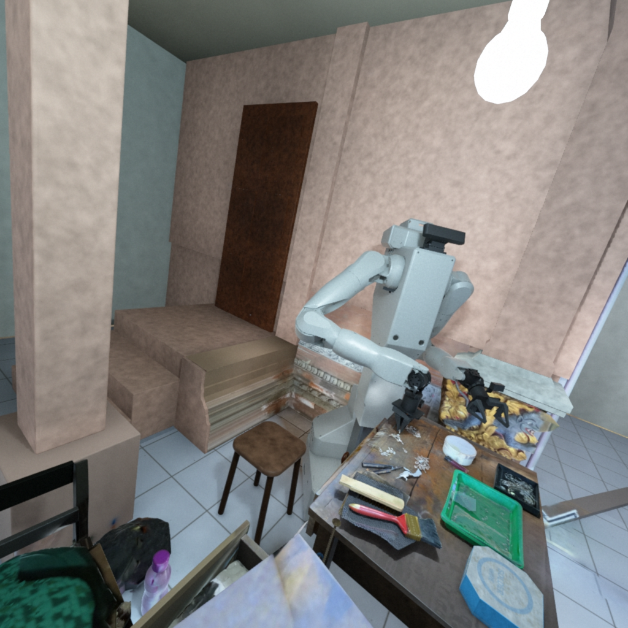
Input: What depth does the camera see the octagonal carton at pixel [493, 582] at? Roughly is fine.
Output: 2 feet
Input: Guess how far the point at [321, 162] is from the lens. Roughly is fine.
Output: 7 feet
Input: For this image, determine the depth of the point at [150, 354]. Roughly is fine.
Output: 7 feet
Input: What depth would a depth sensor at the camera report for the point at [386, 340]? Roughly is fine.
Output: 4 feet
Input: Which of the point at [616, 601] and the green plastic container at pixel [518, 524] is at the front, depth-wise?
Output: the green plastic container at pixel [518, 524]
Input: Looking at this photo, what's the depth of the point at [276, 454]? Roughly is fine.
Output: 5 feet
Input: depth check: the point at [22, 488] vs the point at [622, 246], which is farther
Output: the point at [622, 246]
